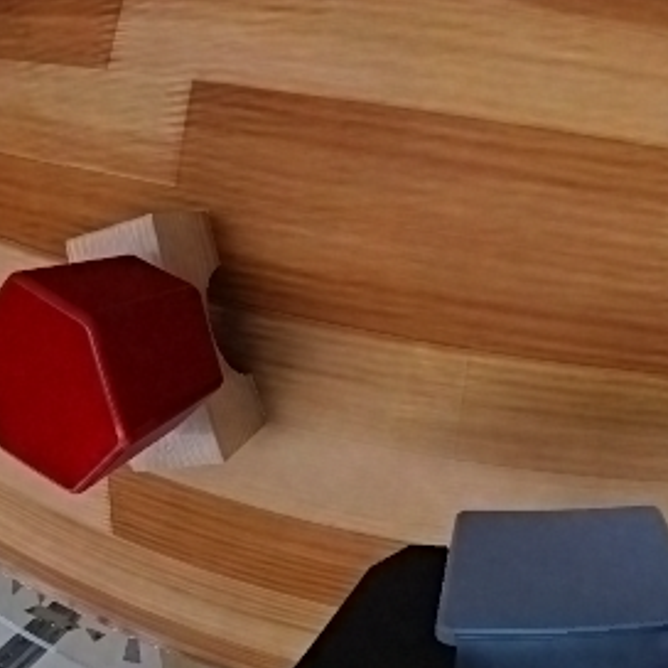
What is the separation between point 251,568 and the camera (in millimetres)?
193

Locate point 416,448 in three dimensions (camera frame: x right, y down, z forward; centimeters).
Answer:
(2.1, 3.1, 16.8)

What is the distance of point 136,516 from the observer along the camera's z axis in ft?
0.662

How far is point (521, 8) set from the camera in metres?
0.134

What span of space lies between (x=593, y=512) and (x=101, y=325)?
8.4cm

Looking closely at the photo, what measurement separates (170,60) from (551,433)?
14.8 cm

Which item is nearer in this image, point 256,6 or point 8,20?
point 256,6

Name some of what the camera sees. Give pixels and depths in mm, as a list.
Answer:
- blue block (612, 639): 56 mm
- red block (38, 357): 108 mm

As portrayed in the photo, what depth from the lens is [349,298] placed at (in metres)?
0.163

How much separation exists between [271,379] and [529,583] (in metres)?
0.116

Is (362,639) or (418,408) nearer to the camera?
(362,639)

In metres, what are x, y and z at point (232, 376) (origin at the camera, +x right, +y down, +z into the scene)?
(-0.027, 0.012, 0.164)

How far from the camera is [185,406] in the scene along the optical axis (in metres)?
0.126

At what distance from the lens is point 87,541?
0.213 m

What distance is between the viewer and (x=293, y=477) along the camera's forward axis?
0.180 m

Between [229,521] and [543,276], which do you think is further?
[229,521]

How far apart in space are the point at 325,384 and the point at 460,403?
1.44 inches

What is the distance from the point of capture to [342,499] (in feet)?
0.583
